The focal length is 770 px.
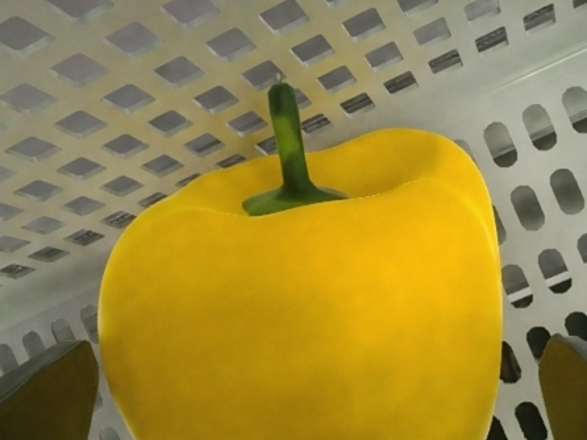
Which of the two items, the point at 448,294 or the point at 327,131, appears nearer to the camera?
the point at 448,294

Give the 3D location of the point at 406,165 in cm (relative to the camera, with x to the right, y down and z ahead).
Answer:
(2.2, -1.1, 15.1)

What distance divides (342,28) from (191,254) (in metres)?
0.05

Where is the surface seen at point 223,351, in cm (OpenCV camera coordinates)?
(-1.1, 2.0, 11.6)

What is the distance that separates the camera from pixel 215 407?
0.12 meters

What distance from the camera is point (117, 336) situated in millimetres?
122

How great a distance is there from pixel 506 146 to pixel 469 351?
10.1 cm

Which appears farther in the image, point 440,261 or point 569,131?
point 569,131

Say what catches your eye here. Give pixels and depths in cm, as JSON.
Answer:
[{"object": "yellow bell pepper", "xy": [267, 282], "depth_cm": 11.3}]

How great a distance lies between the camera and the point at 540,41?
165 millimetres

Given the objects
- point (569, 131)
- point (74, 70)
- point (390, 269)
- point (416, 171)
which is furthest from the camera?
point (74, 70)

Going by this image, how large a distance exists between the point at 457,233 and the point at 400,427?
0.03 metres

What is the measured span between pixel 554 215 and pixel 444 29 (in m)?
0.07

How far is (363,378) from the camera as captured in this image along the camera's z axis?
11.2 cm

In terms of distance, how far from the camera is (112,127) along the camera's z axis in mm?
144

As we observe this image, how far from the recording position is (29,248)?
0.599 ft

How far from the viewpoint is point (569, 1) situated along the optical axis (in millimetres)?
153

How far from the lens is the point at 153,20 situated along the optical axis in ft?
0.39
